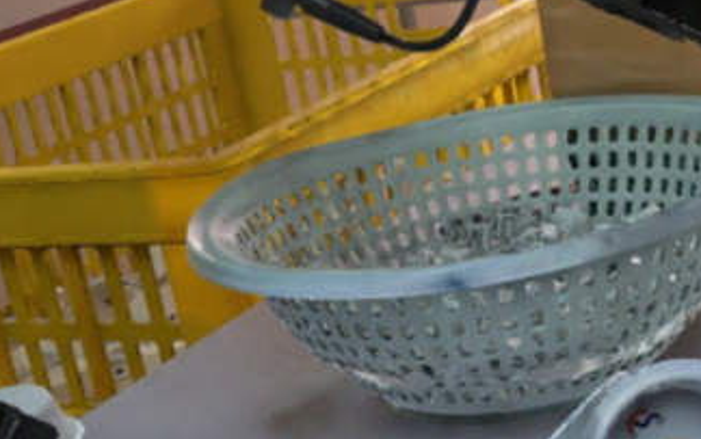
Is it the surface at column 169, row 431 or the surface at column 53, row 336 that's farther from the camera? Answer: the surface at column 53, row 336
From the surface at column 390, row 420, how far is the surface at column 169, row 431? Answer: 4.4 inches
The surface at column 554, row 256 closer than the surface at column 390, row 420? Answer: yes
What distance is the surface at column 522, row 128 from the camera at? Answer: 34.7 inches
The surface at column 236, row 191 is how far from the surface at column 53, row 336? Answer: 16.0 inches
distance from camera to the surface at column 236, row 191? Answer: 32.7 inches
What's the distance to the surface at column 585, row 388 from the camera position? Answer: 28.6 inches
